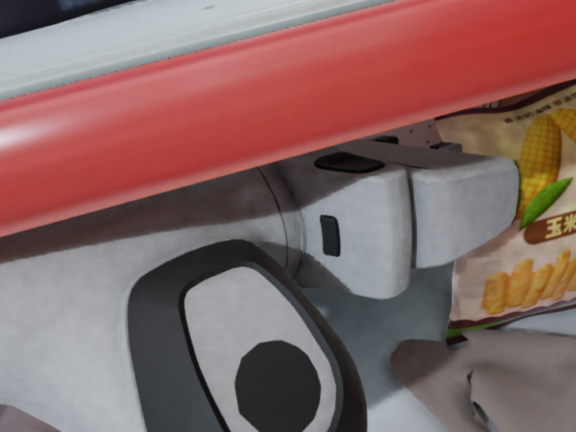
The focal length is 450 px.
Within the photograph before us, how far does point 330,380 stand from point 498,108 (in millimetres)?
301

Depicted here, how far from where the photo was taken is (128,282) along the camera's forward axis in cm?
17.1

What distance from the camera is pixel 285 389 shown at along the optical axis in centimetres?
15.6

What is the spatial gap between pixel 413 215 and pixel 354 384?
0.085 metres

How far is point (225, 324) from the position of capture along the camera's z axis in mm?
159

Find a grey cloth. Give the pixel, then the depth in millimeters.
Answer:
[512,392], 403 millimeters

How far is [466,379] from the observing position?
1.365 ft

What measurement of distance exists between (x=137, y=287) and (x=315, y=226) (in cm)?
9.0

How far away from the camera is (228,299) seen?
6.48 inches

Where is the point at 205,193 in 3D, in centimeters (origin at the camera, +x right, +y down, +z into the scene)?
(-3.8, -1.0, 20.3)

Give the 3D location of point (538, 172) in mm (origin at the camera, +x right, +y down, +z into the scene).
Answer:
(199, -35, 357)

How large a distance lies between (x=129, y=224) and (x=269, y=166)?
7.5 centimetres

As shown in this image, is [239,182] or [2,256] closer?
[2,256]

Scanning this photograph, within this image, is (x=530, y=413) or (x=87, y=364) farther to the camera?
(x=530, y=413)

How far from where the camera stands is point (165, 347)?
15.2cm

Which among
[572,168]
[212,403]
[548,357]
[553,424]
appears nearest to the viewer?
[212,403]

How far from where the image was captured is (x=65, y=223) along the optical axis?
17.2cm

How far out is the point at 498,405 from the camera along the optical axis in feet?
1.290
